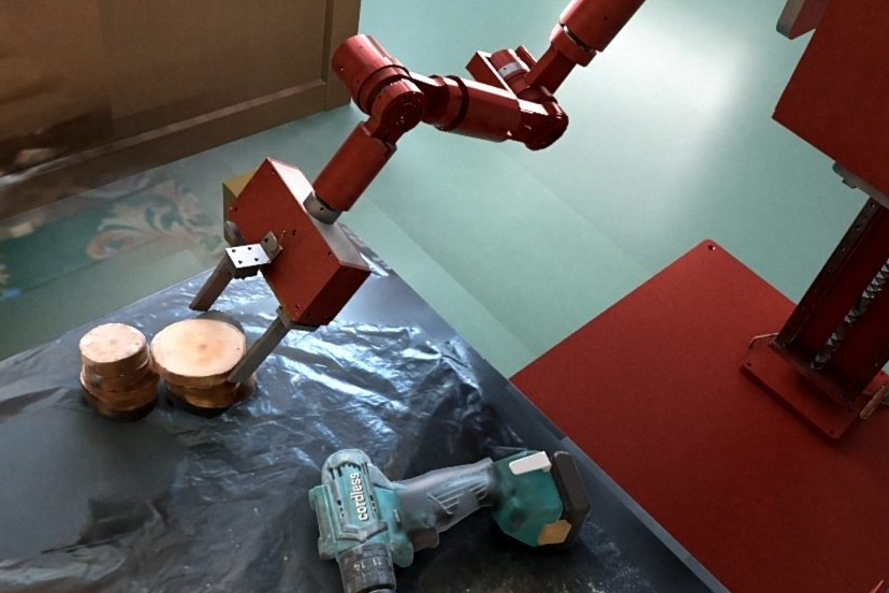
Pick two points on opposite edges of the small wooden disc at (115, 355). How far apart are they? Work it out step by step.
Physical span: about 5.4 cm
Edges: (107, 324), (120, 375)
Span in pixels = sqrt((120 - 107)^2 + (375 - 324)^2) = 53 px
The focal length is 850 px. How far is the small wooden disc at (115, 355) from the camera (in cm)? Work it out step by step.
Depth = focal length * physical span / span in pixels = 850 * 5.4 / 53 = 86.6 cm
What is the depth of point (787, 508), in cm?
111.4
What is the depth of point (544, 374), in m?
1.177
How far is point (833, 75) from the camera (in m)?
0.765
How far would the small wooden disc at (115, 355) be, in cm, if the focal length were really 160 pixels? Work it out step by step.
Depth = focal length * physical span / span in pixels = 160 * 5.4 / 53 = 16.3 cm
